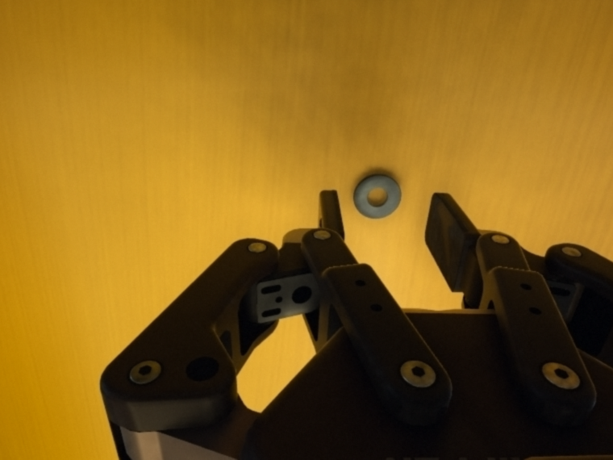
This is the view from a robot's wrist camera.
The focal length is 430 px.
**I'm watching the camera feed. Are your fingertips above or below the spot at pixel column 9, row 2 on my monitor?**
below

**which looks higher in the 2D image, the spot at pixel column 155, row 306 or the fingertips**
the fingertips

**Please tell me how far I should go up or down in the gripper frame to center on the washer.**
up: 0.2 centimetres

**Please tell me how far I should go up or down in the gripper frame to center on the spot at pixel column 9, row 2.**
up: 7.4 centimetres

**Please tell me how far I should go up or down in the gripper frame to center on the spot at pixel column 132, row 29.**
up: 6.6 centimetres

